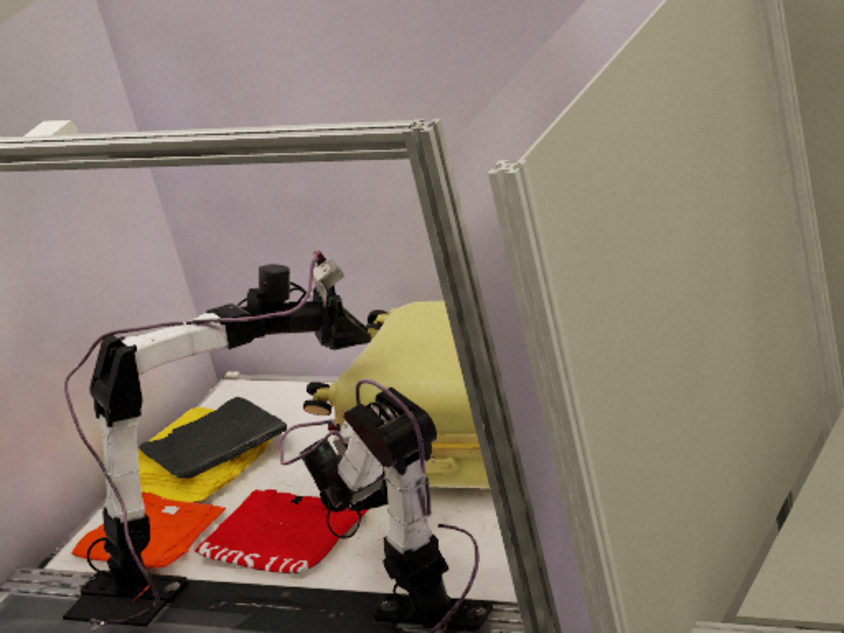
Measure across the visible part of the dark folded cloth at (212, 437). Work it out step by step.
Real size ≈ 24.7 cm
Edges: (159, 464), (266, 411)
Size in pixels = √((266 - 159)² + (464 - 411)²) = 119 px
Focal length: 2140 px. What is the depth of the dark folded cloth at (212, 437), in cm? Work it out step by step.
Depth = focal length × real size / size in pixels = 2140 × 24.7 / 119 = 444.2 cm
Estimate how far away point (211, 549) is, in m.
3.911
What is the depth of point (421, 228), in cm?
420.5
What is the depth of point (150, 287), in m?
4.424
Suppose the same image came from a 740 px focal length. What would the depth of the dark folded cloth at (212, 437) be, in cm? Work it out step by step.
Depth = focal length × real size / size in pixels = 740 × 24.7 / 119 = 153.6 cm
